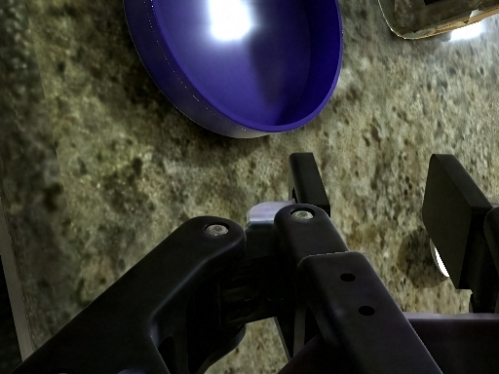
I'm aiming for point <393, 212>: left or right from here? Right, that's it.
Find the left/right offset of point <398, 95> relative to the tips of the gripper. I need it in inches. Best guess: 2.2 in right.
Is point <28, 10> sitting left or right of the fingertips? I'm going with left.
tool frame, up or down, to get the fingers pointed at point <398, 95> The gripper should go down.
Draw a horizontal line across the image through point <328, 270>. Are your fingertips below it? No.
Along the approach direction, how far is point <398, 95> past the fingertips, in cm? Roughly 20.1 cm.
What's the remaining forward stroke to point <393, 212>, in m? Approximately 0.154 m.
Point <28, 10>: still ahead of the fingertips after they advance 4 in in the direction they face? no
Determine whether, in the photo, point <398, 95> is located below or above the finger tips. Point <398, 95> appears above the finger tips in the photo.
